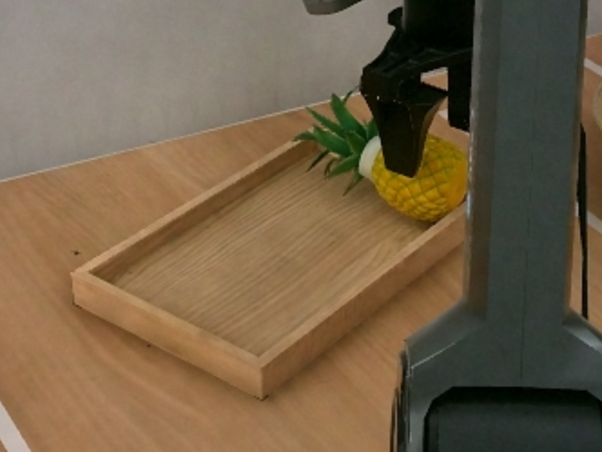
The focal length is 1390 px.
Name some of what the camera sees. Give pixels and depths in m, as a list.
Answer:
- pineapple (432, 191): 0.942 m

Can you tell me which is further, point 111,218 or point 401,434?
point 111,218

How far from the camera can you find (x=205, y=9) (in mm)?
1047

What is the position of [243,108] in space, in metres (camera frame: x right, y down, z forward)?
(-0.046, -0.094, 1.115)

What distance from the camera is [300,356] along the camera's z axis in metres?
0.842

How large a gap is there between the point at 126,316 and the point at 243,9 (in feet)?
0.983

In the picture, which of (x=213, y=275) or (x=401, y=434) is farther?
(x=213, y=275)

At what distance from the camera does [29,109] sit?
1020mm

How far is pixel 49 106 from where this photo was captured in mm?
1026

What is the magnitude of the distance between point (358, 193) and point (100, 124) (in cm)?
20.6

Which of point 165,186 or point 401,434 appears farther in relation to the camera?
point 165,186

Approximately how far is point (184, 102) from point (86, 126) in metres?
0.081

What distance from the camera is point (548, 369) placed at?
0.555 metres

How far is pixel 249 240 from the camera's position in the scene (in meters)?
0.953

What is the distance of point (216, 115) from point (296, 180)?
0.388 ft

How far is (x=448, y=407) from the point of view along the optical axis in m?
0.563

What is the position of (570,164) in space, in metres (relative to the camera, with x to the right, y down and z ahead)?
(0.105, -0.024, 0.541)

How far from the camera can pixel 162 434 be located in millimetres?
799
